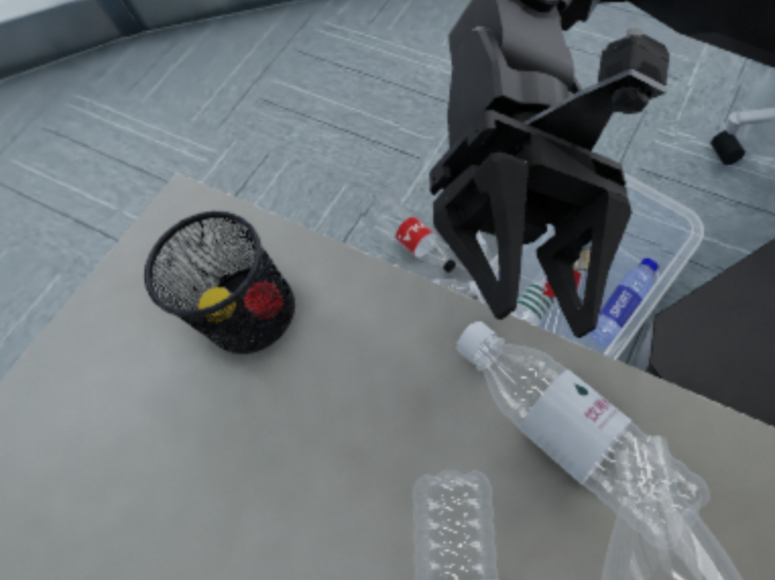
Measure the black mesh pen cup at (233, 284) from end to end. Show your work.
Real size ≈ 12.8 cm
Edge pixels: (161, 236), (290, 322)
Apparent size = √((290 − 161)² + (322 − 236)²) = 155 px
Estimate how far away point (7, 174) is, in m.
1.680
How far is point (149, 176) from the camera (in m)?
1.636
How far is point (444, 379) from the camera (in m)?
0.540
